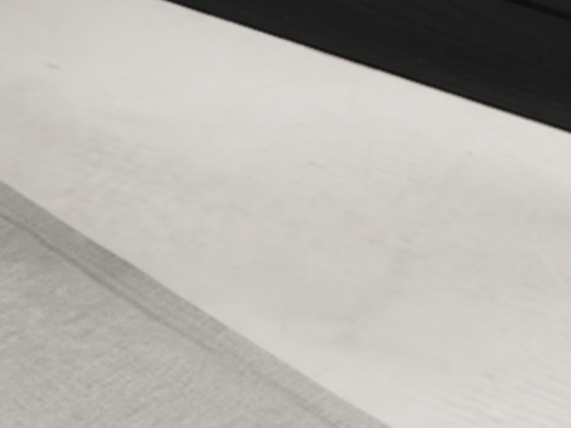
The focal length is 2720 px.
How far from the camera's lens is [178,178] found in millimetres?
863

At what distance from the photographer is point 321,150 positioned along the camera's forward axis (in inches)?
34.70

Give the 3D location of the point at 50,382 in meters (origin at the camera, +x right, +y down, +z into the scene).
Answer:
(-0.067, 0.048, 0.778)

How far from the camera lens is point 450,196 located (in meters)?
0.866

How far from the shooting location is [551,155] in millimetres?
888

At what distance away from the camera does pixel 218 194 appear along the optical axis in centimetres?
85.8

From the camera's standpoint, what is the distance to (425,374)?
79.4cm

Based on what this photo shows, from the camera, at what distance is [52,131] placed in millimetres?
879

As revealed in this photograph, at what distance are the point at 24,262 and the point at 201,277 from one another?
5.4cm

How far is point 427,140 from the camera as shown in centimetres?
89.0

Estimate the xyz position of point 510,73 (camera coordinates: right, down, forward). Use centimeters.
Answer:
(7.6, -4.7, 92.6)

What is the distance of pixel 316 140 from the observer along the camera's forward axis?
88.6 cm

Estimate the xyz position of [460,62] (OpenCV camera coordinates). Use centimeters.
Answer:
(5.9, -5.2, 92.9)

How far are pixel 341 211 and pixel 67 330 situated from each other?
0.106 metres
